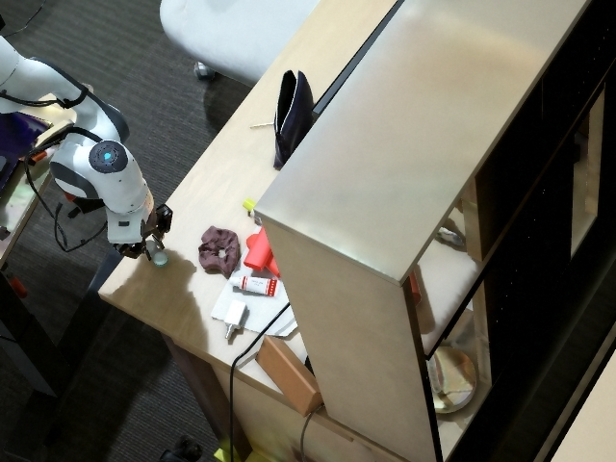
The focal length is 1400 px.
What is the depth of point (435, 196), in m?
1.97
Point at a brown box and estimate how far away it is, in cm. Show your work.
Location: (293, 387)
Endpoints: (262, 342), (316, 406)
Apparent span = sqrt((316 - 262)**2 + (406 - 342)**2) = 84 px
True span ~ 16.2 cm
Depth = focal length * true span / apparent span = 1400 * 16.2 / 84 = 270.0 cm
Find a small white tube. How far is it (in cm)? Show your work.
Location: (251, 283)
Endpoints: (239, 280), (279, 288)
Apparent span = sqrt((279 - 239)**2 + (288 - 280)**2) = 41 px
True span ~ 8.0 cm
Depth = focal length * true span / apparent span = 1400 * 8.0 / 41 = 273.2 cm
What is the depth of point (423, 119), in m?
2.04
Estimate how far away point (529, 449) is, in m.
3.36
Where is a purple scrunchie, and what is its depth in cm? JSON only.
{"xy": [225, 238], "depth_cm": 286.5}
